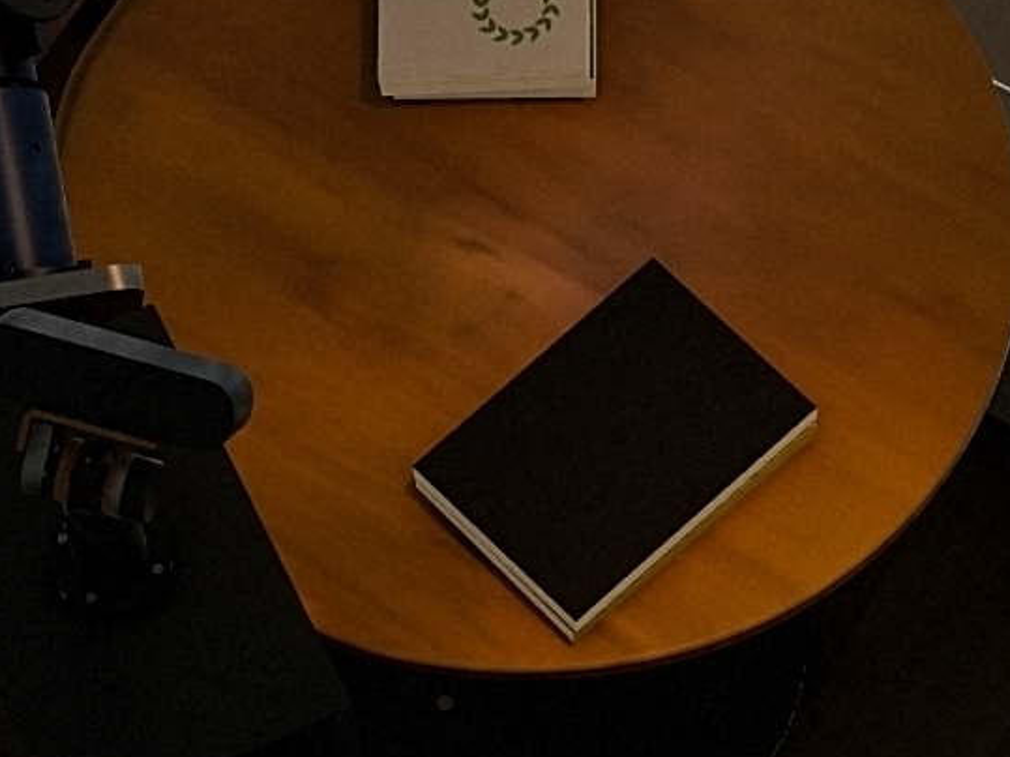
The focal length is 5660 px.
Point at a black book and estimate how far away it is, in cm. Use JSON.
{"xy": [649, 386], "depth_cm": 397.2}
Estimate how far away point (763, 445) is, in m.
3.953
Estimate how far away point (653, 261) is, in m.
4.013
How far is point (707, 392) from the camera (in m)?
3.970
